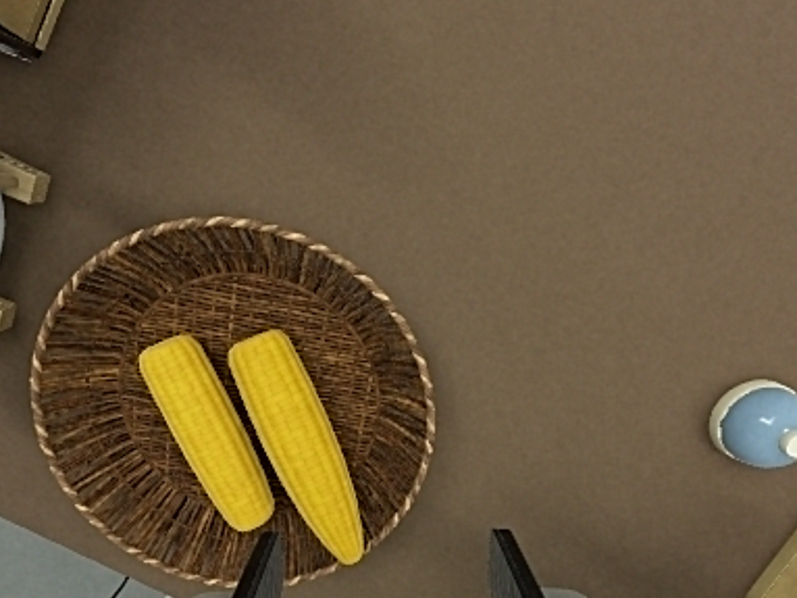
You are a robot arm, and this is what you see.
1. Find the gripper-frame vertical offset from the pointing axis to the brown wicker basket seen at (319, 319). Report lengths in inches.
In the gripper frame, the vertical correction needed to align with the brown wicker basket seen at (319, 319) is 2 inches up.
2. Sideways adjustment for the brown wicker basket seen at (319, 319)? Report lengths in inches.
The sideways correction needed to align the end effector with the brown wicker basket seen at (319, 319) is 2 inches to the left.
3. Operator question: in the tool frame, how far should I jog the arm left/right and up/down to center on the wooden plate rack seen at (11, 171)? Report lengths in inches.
Aligning the claw with the wooden plate rack seen at (11, 171) in the end effector's frame takes 9 inches to the left and 6 inches up.
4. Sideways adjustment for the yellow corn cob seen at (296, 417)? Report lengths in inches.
The sideways correction needed to align the end effector with the yellow corn cob seen at (296, 417) is 2 inches to the left.
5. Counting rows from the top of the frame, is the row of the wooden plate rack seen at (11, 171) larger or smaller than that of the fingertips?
The row number is smaller for the wooden plate rack seen at (11, 171).
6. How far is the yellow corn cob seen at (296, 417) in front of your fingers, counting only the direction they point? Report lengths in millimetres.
In the gripper's forward direction, the gap from the tips to the yellow corn cob seen at (296, 417) measures 159 millimetres.
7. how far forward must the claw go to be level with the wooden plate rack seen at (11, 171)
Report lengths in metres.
Projected onto the approach axis, the distance from the fingertips to the wooden plate rack seen at (11, 171) comes to 0.18 metres.
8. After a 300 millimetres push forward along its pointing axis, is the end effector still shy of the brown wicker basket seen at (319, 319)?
no
